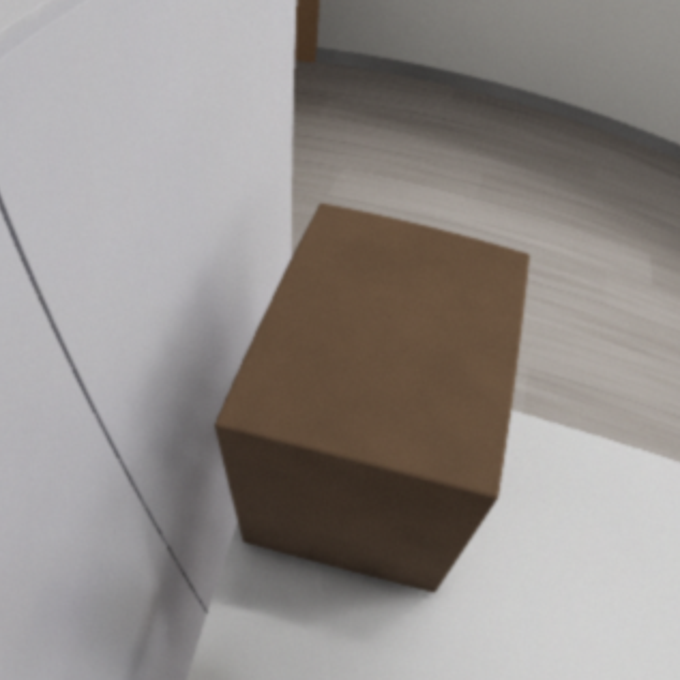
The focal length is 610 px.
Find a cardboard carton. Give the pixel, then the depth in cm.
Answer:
(417, 387), 43.9 cm

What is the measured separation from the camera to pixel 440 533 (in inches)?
17.52

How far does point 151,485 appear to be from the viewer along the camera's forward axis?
0.507 m

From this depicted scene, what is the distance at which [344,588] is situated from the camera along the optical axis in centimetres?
55.1

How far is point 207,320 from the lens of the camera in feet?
1.866

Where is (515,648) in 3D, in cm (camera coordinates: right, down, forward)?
(17.2, 29.2, 51.7)

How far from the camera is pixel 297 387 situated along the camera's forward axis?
43.3 centimetres

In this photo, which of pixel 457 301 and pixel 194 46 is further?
pixel 457 301

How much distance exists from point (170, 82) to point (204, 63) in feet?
0.172

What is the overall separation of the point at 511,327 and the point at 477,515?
0.527 feet

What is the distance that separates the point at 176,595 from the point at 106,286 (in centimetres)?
41.3

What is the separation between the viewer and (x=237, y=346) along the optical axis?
684 mm

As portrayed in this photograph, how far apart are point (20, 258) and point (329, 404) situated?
23.0cm

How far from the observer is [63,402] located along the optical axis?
0.343m

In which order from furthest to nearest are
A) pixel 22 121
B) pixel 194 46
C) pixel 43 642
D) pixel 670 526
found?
1. pixel 670 526
2. pixel 194 46
3. pixel 43 642
4. pixel 22 121

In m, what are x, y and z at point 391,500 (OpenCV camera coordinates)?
(0.037, 0.115, 0.426)

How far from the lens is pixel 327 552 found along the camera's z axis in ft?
1.762

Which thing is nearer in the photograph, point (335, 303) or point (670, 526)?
point (335, 303)
